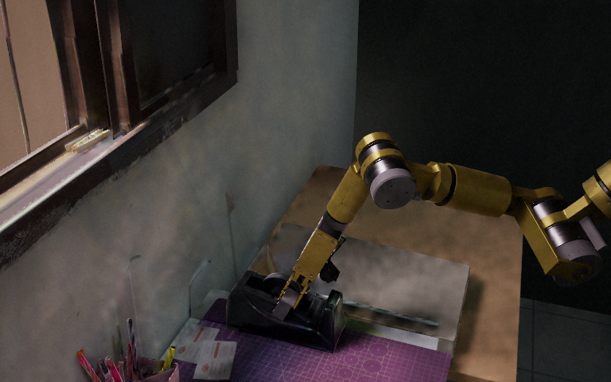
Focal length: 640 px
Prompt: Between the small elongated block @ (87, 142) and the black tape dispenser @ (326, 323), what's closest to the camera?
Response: the small elongated block

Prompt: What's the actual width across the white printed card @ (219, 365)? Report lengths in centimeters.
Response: 6.0 cm

